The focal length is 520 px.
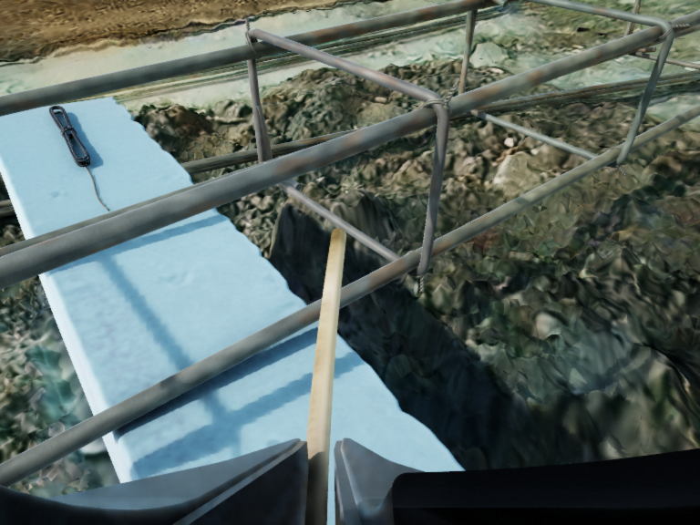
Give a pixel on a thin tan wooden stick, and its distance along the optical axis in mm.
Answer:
[329,344], 124 mm

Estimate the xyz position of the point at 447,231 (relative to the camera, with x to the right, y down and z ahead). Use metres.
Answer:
(0.119, -0.039, 0.644)

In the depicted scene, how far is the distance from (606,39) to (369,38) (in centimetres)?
66.1

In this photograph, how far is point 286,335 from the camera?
220mm

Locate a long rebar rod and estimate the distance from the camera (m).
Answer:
[641, 79], 1.006 m

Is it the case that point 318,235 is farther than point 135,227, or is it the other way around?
point 318,235

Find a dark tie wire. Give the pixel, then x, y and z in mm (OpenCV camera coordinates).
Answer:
(57, 121), at (-214, -103, 383)

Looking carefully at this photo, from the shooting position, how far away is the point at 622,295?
51.1 centimetres

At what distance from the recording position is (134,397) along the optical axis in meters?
0.19

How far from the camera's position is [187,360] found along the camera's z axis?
0.714 feet

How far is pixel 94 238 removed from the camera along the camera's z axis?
146 mm

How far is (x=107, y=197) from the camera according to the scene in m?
0.31

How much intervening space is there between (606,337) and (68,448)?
0.43 meters

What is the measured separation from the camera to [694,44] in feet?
4.41

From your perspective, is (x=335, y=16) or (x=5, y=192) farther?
(x=335, y=16)

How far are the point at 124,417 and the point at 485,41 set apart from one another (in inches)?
60.52

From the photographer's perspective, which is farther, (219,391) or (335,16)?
(335,16)

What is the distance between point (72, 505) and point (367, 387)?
196mm

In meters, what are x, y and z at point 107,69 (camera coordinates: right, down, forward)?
(-0.581, -0.461, 1.252)

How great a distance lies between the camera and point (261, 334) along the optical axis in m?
0.21

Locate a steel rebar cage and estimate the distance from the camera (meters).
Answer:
[156, 212], 0.154 meters
